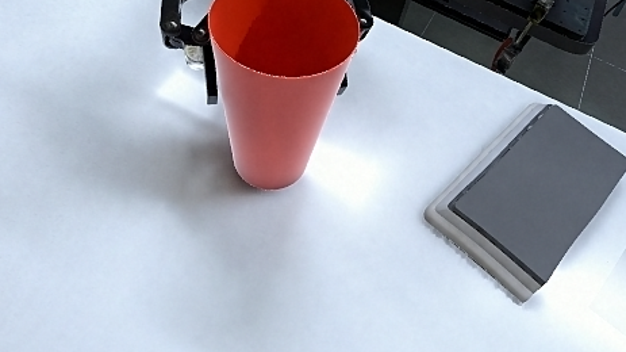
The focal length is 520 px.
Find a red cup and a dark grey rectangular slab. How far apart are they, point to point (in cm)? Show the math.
Red cup: at (257, 29), depth ≈ 35.0 cm
Dark grey rectangular slab: at (510, 228), depth ≈ 38.9 cm
Offset across the image ≈ 23.4 cm
Depth offset = 38.9 - 35.0 = 3.9 cm
Total distance = √(offset across the image² + depth offset²) = √(23.4² + 3.9²) = 23.7 cm
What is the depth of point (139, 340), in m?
0.322
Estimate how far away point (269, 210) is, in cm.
38.9
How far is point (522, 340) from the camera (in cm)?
36.2
